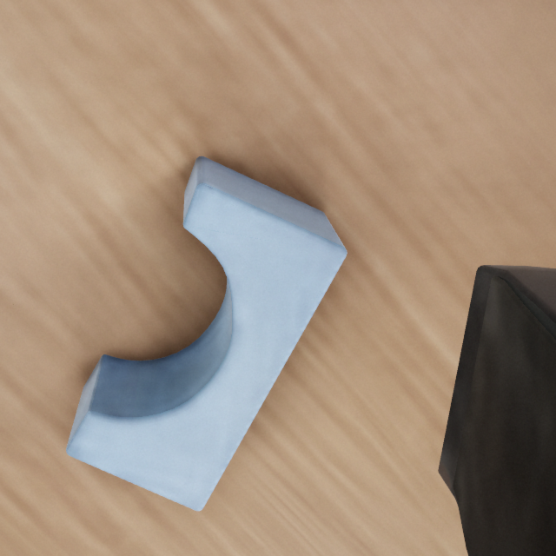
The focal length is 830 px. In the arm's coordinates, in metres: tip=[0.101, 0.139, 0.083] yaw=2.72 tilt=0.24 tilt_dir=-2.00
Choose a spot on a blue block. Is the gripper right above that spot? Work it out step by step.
Blue block: at (173, 438)
Where the gripper would land: (191, 205)
Error right in the image ≈ -0.004 m
Error up in the image ≈ -0.047 m
Image right, in the arm's axes = (cos(yaw), sin(yaw)) = (cos(2.72), sin(2.72)) = (-0.912, 0.409)
Image up, in the arm's axes = (-sin(yaw), cos(yaw)) = (-0.409, -0.912)
Move = error right · image right + error up · image up = -0.004 · (-0.912, 0.409) + (-0.047) · (-0.409, -0.912) = (0.023, 0.041) m
New position = tip + move = (0.101, 0.139) + (0.023, 0.041) = (0.124, 0.180) m
Length of the move = √(0.023² + 0.041²) = 0.047 m
Lined up (within 0.02 m)? 0.047 ≥ 0.02, so no
